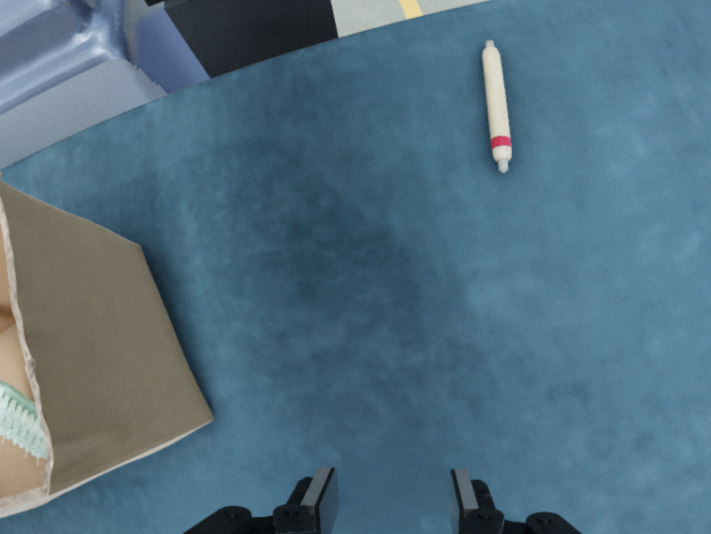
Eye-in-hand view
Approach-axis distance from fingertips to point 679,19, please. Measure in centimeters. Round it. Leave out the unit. 15
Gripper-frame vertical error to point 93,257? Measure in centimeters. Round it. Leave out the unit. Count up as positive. 9
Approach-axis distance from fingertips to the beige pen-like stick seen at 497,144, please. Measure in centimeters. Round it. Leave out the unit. 12
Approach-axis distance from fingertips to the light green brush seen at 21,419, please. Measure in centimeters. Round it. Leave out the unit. 4
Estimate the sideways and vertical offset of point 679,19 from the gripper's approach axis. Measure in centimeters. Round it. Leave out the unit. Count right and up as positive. [23, 29]
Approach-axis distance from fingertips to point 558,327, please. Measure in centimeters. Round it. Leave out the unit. 11
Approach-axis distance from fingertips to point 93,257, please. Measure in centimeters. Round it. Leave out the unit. 3
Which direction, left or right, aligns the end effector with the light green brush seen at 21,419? left
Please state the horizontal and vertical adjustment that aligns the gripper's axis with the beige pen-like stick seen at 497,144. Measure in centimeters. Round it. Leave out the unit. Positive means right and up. [6, 17]
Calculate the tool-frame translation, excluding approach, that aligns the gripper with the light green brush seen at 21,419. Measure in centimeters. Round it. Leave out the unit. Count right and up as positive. [-23, -1]
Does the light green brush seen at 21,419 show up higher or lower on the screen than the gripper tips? higher
